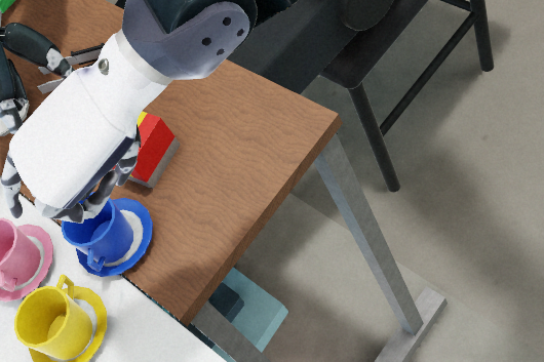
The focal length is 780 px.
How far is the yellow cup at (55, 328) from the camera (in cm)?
79.0
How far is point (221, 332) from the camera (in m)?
0.871
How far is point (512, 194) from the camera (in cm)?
149.9
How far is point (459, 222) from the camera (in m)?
1.507
